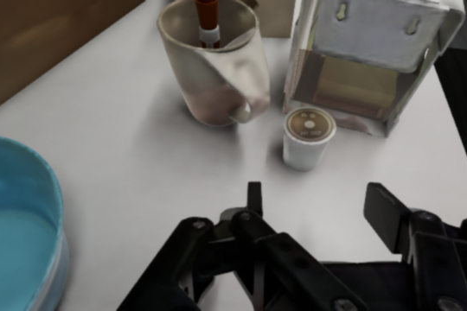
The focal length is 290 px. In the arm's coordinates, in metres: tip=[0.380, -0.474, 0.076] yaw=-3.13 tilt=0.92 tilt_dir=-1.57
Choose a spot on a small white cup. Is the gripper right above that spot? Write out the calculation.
Small white cup: pixel (302, 146)
Spot straight below the gripper: (291, 242)
Offset right in the picture ≈ 0.008 m
Offset up in the picture ≈ 0.068 m
Picture right, in the arm's axes = (cos(yaw), sin(yaw)) = (cos(-3.13), sin(-3.13)) = (-1.000, -0.012)
Picture up, in the arm's axes = (-sin(yaw), cos(yaw)) = (0.012, -1.000)
Move = offset right × picture right + offset up × picture up = 0.008 × (-1.000, -0.012) + 0.068 × (0.012, -1.000) = (-0.007, -0.068) m
Goal = tip + move = (0.380, -0.474) + (-0.007, -0.068) = (0.373, -0.542) m
Length of the move = √((-0.007)² + (-0.068)²) = 0.068 m
Lined up (within 0.02 m)? 0.068 ≥ 0.02, so no
